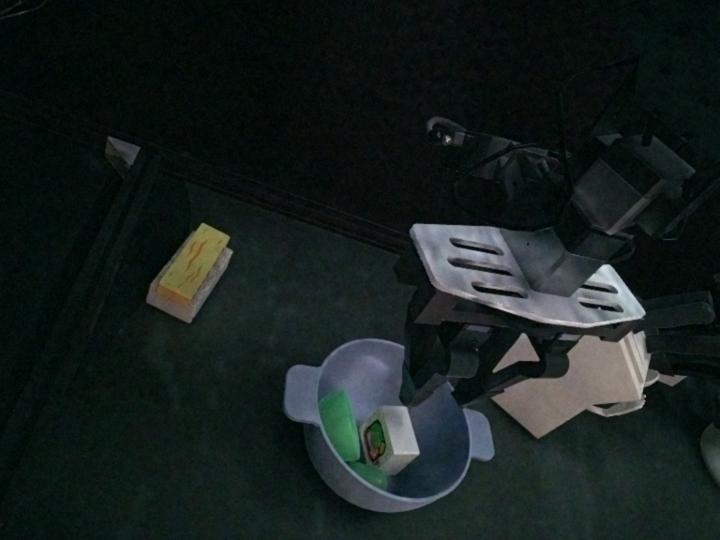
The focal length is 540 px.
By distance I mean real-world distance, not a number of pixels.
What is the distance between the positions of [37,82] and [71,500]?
351 millimetres

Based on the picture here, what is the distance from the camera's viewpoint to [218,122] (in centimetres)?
49.1

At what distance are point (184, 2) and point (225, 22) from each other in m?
0.033

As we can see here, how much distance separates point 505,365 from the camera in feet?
1.535

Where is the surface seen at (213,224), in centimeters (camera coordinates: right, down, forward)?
(-13.1, -4.0, 48.5)

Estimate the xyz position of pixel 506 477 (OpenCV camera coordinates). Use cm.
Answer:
(11.9, 16.9, 44.3)

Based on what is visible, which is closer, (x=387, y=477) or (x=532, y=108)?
(x=387, y=477)

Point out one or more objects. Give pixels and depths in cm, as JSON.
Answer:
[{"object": "knife handles", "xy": [681, 311], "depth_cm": 41.1}, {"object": "yellow block", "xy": [195, 253], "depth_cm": 40.9}]

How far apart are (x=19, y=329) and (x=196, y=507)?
0.527 feet

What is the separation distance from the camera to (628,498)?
48.9 centimetres

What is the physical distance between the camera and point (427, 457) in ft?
1.325

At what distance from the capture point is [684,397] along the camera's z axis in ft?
2.104

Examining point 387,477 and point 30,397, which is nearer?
point 30,397

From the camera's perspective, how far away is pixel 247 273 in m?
0.465

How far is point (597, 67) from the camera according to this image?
22.8cm

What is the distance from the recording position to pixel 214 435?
14.07 inches

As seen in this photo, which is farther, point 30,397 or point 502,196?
point 502,196

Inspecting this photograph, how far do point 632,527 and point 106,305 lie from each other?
0.465m
